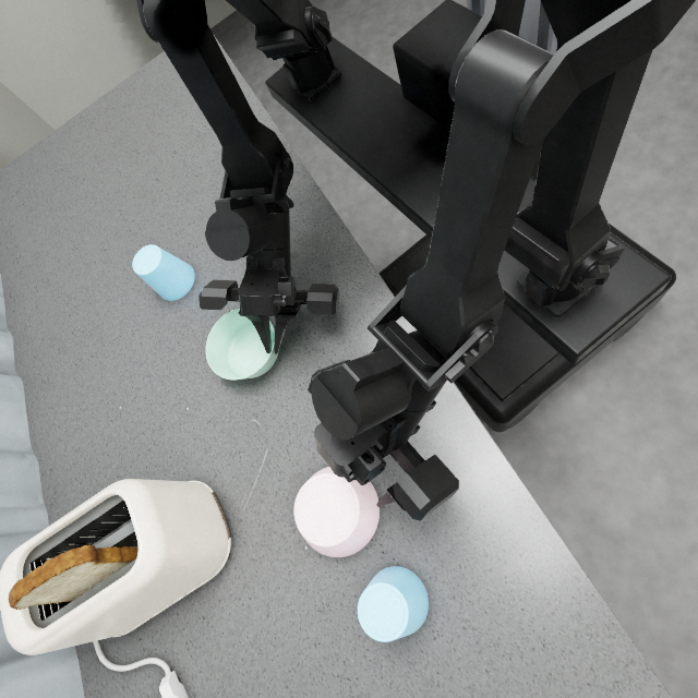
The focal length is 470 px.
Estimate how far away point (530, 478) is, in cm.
129.8
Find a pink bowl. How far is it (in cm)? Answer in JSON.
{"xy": [347, 527], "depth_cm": 57.0}
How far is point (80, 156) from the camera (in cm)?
104.4
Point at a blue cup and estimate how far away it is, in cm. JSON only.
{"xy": [388, 602], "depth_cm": 49.9}
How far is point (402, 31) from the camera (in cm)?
200.4
